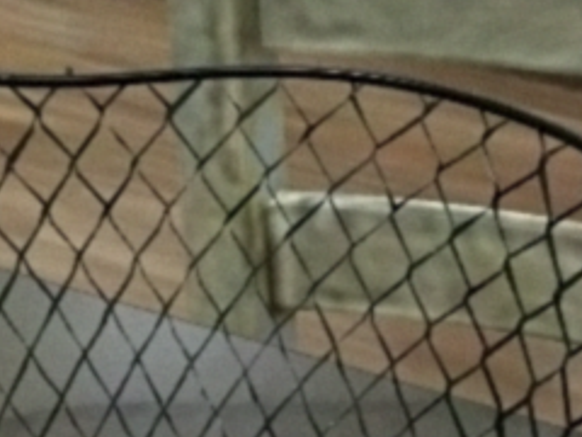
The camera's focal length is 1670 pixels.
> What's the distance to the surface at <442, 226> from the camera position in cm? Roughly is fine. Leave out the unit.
58
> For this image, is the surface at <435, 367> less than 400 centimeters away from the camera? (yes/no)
yes
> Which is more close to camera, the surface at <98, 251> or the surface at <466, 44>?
surface at <466, 44>
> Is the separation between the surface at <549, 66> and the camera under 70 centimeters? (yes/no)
yes
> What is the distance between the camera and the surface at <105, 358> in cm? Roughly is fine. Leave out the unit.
39
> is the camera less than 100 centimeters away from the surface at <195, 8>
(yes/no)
yes
